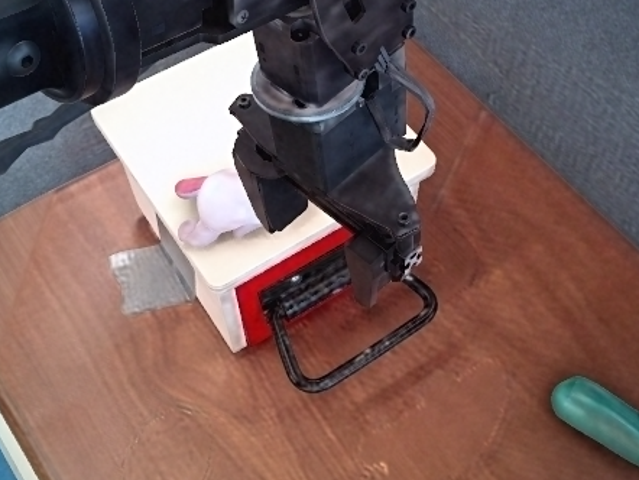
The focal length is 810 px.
d(the plush toy @ 224,197, the teal capsule @ 583,404) = 23.7 centimeters
the plush toy @ 224,197 camera depth = 41.3 centimeters
the spot at pixel 360,168 vs the spot at pixel 555,417 nearer camera = The spot at pixel 360,168
Euclidean the spot at pixel 472,460–the spot at pixel 181,164 = 24.0 centimeters
sensor-to-teal capsule @ 583,404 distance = 46.3 centimeters
the spot at pixel 166,28 camera distance = 20.4 centimeters
